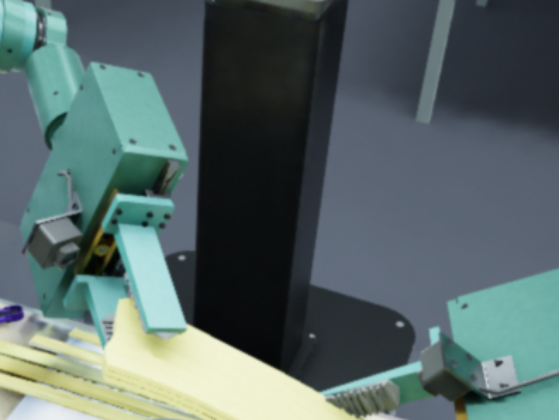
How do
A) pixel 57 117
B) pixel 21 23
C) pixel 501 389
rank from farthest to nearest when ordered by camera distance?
pixel 21 23 > pixel 57 117 > pixel 501 389

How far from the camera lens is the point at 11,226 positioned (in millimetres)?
2223

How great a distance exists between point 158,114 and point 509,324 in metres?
0.247

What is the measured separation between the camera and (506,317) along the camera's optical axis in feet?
1.741

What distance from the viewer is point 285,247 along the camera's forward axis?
3.772 ft

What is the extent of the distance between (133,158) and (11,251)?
5.677 ft

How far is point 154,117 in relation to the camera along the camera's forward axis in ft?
1.794

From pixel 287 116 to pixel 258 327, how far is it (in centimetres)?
34.1

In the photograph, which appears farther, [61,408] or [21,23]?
[61,408]

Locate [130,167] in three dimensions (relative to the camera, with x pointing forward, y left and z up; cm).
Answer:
(51.6, 8.8, 2.5)

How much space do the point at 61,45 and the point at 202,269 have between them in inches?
23.60

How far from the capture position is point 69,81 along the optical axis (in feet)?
2.070

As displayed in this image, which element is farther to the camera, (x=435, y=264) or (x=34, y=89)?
(x=435, y=264)

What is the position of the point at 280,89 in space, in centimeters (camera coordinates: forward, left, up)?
(102.6, -0.1, 13.9)

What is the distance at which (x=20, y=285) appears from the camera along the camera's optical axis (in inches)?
80.41

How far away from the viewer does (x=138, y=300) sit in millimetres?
495

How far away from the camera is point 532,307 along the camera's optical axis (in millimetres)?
528
